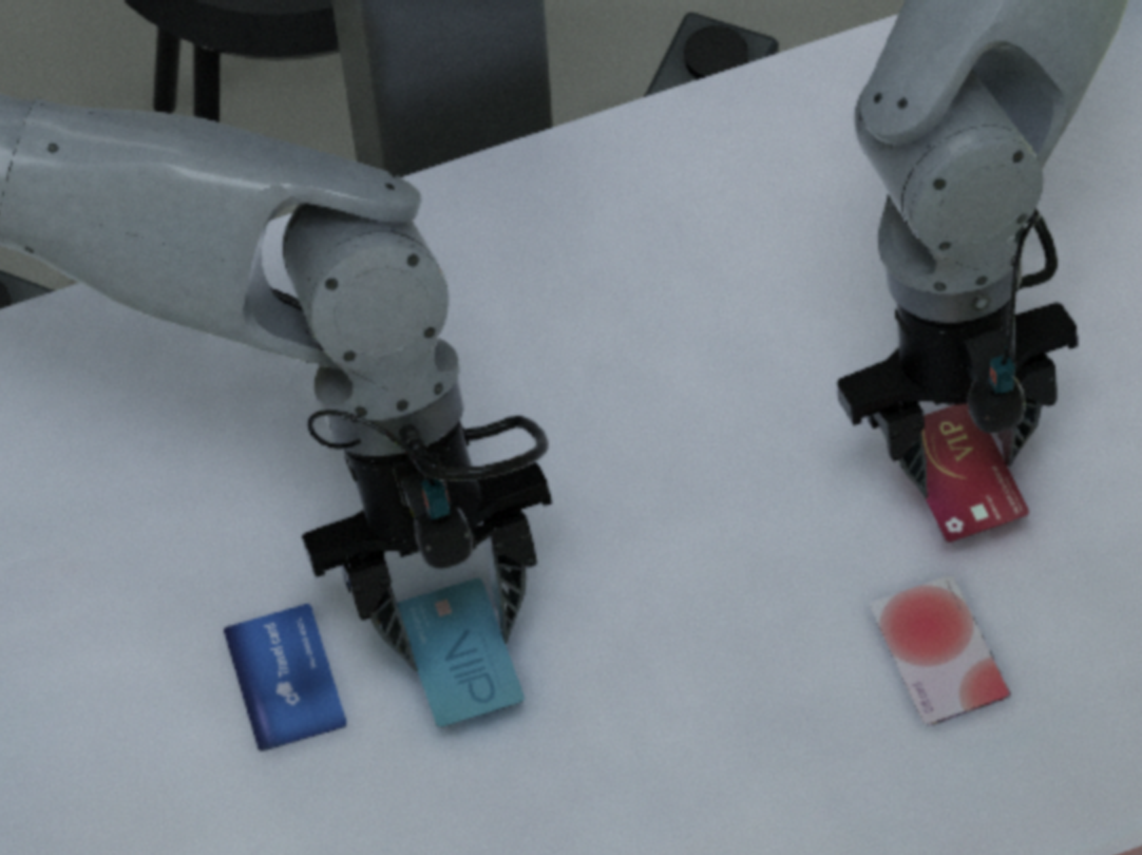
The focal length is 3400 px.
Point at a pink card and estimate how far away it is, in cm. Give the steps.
Location: (950, 685)
Opposite edges: (897, 669), (979, 631)
Apparent size = √((979 − 897)² + (669 − 631)²) = 90 px
Physical size ≈ 5.5 cm
Depth = focal length × physical size ÷ apparent size = 3400 × 5.5 ÷ 90 = 207.8 cm
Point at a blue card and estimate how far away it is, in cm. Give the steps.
Location: (290, 672)
Opposite edges: (240, 690), (328, 664)
Apparent size = √((328 − 240)² + (690 − 664)²) = 92 px
Physical size ≈ 5.4 cm
Depth = focal length × physical size ÷ apparent size = 3400 × 5.4 ÷ 92 = 199.6 cm
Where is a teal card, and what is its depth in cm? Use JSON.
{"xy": [450, 621], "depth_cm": 200.0}
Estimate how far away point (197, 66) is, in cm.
270.2
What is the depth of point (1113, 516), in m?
2.043
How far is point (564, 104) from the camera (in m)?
3.113
